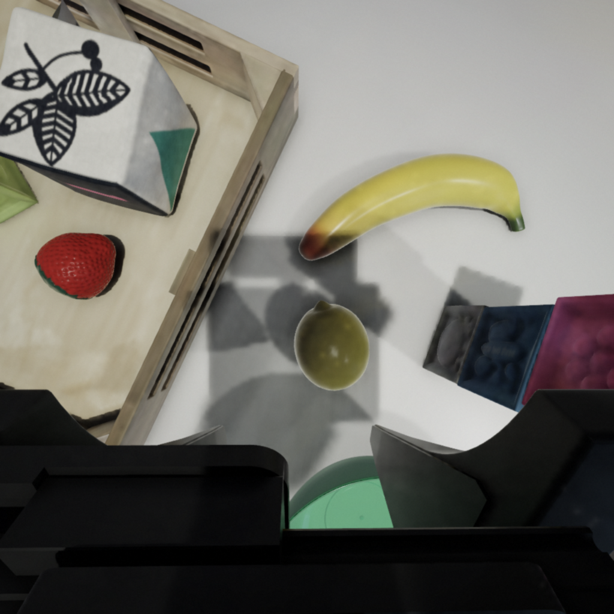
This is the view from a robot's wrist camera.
Operator: What is the depth value of the lemon at (x=345, y=348) in mm? Return JSON.
Robot: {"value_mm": 197}
Operator: The toy banana at (x=412, y=187) is it farther from camera than point (x=409, y=408)? Return JSON.
Robot: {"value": false}
Operator: Which is further off, the dark blue block at (x=501, y=347) or point (x=95, y=303)? Return JSON.
Robot: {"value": "point (x=95, y=303)"}
Operator: Any idea how far the dark blue block at (x=501, y=347) is from point (x=219, y=229) in mm? Return JSON.
Robot: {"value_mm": 179}
Operator: Could you check which is nearer to the camera, the gray block at (x=447, y=333) or point (x=219, y=229)? Return JSON.
Robot: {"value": "point (x=219, y=229)"}
